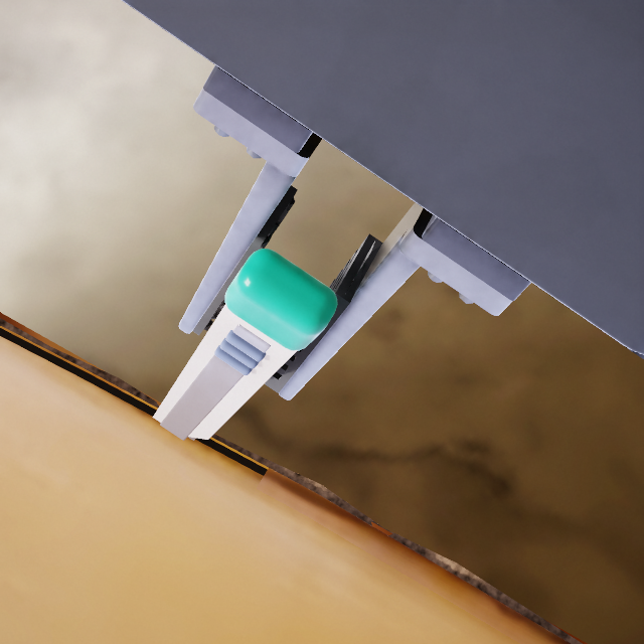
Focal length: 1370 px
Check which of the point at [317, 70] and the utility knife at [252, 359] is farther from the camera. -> The utility knife at [252, 359].
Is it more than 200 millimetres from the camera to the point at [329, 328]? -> Yes.
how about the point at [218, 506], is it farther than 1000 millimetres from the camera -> No.
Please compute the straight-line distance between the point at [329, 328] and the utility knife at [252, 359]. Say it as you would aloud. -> Twenty-one millimetres.
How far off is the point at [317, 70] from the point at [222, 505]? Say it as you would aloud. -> One hundred ninety-four millimetres.
